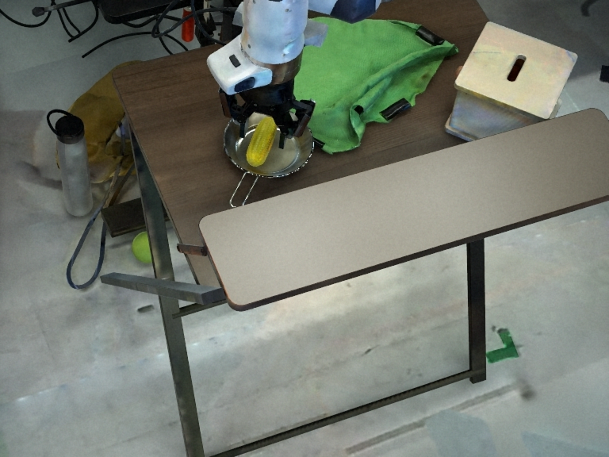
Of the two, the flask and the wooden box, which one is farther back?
the flask

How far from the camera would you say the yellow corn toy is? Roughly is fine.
7 ft

